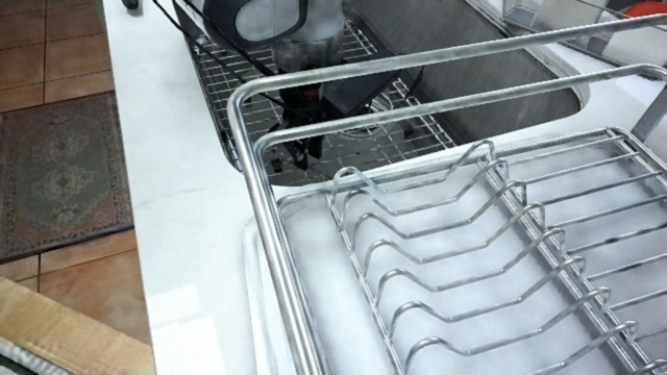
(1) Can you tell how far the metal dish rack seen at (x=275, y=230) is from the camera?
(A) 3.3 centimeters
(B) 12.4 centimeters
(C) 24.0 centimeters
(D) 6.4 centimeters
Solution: C
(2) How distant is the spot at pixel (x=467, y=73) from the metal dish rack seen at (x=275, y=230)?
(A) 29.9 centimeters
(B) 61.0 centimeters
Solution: B
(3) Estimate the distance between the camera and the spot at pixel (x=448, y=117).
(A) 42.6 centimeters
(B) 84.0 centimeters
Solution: B
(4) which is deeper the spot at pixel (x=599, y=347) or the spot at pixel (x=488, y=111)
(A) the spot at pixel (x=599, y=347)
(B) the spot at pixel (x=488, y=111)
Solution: B
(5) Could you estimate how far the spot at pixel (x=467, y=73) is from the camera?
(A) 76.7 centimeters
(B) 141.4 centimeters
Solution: A
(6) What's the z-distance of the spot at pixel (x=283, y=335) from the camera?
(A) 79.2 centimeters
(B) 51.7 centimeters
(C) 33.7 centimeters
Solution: C
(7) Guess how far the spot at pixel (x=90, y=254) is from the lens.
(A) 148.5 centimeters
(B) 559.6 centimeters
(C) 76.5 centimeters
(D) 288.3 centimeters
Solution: A
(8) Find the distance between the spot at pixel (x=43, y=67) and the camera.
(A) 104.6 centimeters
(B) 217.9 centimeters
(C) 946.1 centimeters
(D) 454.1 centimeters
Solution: B
